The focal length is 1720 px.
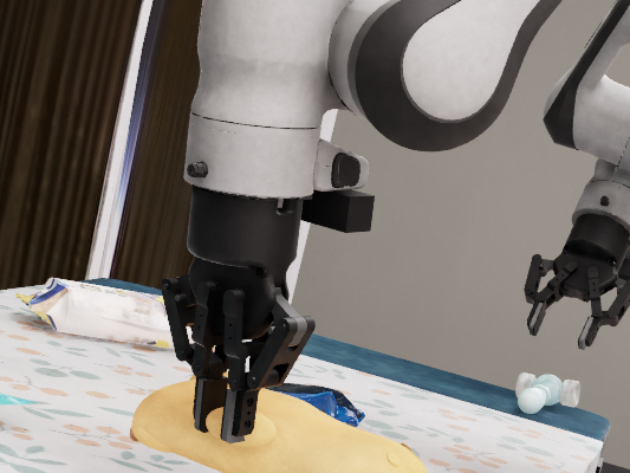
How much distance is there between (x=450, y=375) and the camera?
219.9 centimetres

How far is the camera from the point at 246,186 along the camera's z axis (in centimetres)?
111.4

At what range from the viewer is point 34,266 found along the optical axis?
8.001 feet

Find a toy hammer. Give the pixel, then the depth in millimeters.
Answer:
[528,400], 2036 millimeters

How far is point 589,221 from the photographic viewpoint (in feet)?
7.112

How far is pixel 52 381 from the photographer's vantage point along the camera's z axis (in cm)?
158.1

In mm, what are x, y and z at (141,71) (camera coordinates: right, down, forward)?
(-259, -246, 2563)

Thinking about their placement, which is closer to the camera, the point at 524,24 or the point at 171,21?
the point at 524,24

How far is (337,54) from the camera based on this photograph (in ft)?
3.652

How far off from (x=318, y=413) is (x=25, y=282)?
1.250 m

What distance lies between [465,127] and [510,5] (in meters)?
0.079

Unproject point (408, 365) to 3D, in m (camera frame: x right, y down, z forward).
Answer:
(0.119, 0.165, 2.193)

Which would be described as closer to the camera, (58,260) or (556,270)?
(556,270)

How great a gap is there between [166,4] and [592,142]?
748 mm

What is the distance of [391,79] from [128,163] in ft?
5.155

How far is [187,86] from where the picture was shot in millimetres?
2650

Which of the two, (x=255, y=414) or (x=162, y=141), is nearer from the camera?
(x=255, y=414)

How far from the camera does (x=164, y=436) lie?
1229mm
